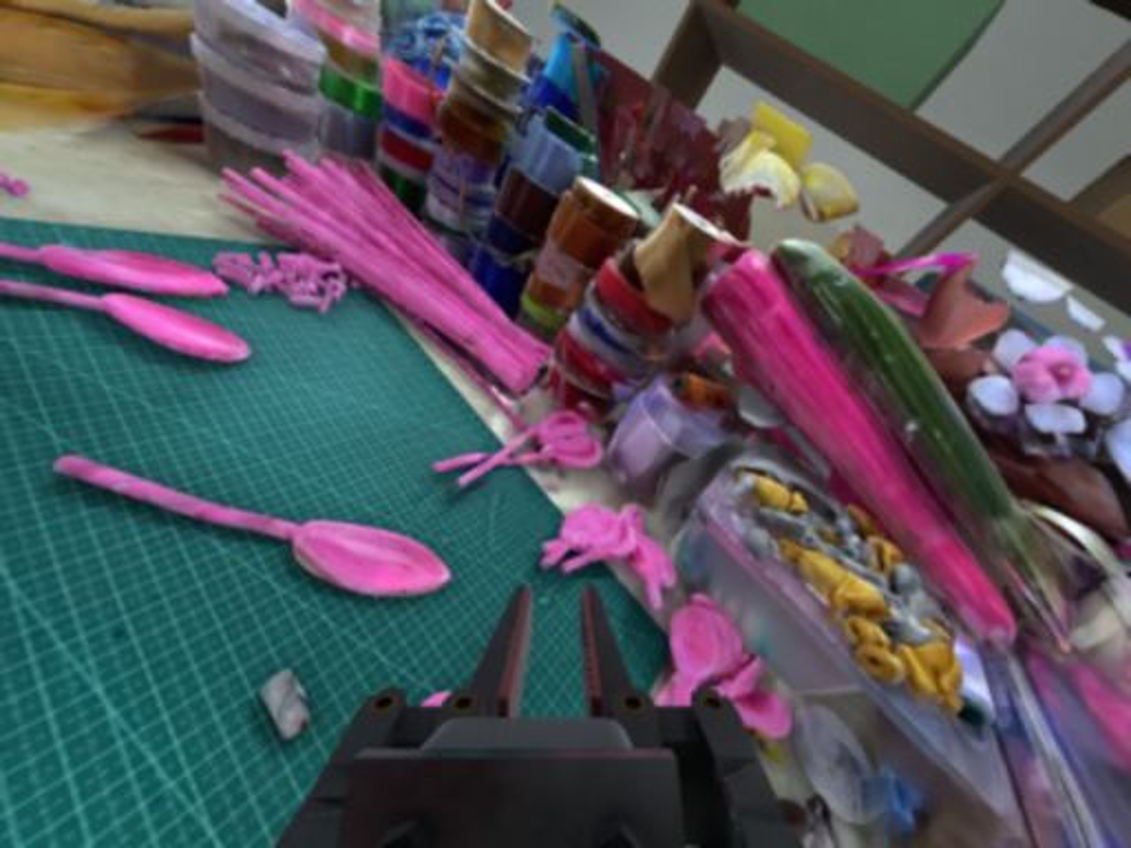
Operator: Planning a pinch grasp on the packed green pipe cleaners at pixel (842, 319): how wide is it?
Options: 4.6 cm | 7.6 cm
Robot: 4.6 cm
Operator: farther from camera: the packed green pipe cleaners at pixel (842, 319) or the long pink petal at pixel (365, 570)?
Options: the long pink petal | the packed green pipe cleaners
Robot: the packed green pipe cleaners
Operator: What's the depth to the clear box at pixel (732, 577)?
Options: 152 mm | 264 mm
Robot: 264 mm
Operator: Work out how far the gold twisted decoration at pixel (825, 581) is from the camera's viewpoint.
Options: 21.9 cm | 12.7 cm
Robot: 21.9 cm
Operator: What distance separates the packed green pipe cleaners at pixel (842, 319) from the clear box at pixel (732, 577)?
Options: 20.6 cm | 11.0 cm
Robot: 20.6 cm
